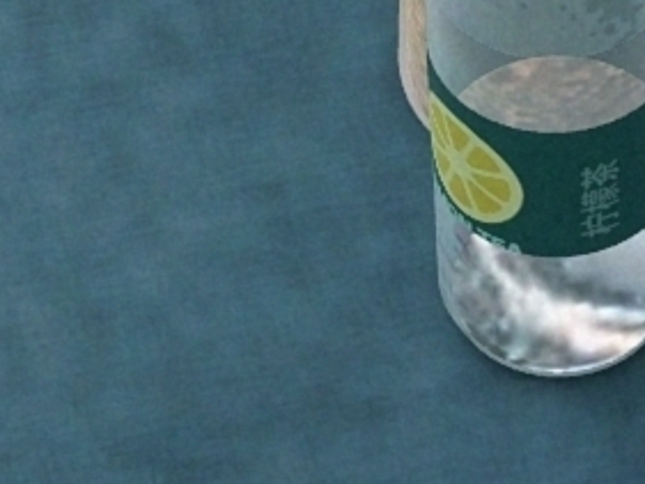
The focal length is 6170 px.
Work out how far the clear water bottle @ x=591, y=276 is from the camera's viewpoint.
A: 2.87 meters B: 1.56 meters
B
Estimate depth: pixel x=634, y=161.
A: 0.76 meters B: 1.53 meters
B
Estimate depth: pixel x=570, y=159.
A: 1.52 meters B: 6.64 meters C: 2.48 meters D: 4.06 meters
A
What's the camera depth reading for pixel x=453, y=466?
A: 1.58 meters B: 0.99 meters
A
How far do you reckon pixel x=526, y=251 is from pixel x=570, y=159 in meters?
0.04 meters.
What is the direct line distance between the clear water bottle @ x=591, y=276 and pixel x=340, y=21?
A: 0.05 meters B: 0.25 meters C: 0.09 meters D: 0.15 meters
D
